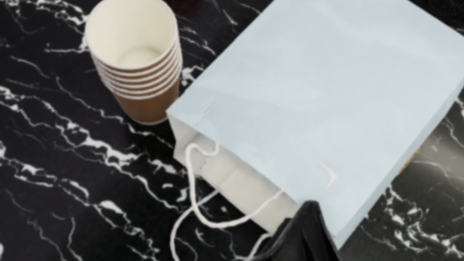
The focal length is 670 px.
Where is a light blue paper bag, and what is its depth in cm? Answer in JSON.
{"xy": [337, 36], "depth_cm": 68.5}
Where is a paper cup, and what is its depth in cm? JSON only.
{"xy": [136, 27], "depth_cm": 70.3}
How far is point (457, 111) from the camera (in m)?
0.809
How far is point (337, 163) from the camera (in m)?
0.626
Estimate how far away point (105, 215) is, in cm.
72.7
